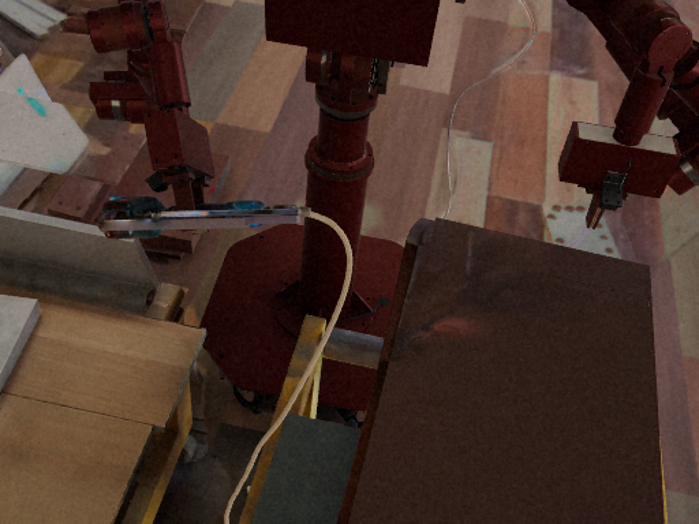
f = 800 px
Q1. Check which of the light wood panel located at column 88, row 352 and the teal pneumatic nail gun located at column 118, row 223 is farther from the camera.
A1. the light wood panel

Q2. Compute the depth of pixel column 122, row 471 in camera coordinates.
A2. 1.203 metres

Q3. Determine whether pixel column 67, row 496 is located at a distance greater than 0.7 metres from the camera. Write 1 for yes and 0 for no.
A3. 1

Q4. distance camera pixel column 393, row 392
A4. 0.971 metres

